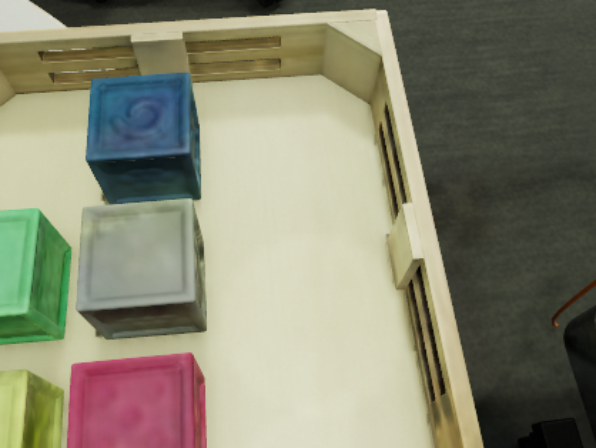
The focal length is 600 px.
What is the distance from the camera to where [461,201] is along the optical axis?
122.1 cm

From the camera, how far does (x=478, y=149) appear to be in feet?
4.19

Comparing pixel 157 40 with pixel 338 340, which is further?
pixel 157 40

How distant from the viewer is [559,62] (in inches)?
54.49

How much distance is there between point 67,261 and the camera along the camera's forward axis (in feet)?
1.10

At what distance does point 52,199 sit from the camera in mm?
357

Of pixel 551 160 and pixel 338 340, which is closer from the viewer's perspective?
pixel 338 340

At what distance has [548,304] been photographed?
3.718 feet

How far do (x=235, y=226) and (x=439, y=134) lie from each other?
101.5cm

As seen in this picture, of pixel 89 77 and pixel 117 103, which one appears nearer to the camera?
pixel 117 103

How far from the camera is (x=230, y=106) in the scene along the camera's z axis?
0.39 meters

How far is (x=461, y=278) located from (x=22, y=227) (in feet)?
3.19

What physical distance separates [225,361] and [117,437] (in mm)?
78

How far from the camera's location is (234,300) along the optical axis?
33.4cm

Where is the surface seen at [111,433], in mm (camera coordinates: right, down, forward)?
(-79, 89, 255)

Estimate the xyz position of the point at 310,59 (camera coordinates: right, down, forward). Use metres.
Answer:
(0.008, -0.107, 0.388)

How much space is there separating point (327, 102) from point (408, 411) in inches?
7.81
